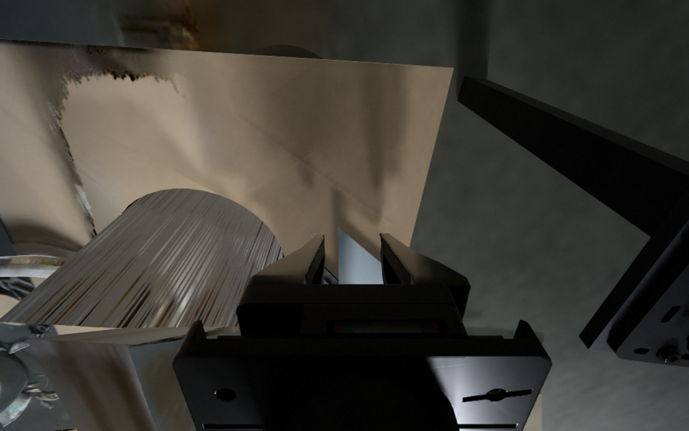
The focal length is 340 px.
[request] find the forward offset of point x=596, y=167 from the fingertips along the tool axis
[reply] About 11.5 centimetres.
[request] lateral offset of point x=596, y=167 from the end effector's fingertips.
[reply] 21.0 centimetres to the right.
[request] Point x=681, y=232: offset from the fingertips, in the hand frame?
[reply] 19.2 centimetres to the right, 0.0 centimetres up and 1.0 centimetres forward.
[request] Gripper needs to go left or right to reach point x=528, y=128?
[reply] Right.
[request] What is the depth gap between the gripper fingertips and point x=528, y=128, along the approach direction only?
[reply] About 23.8 centimetres.
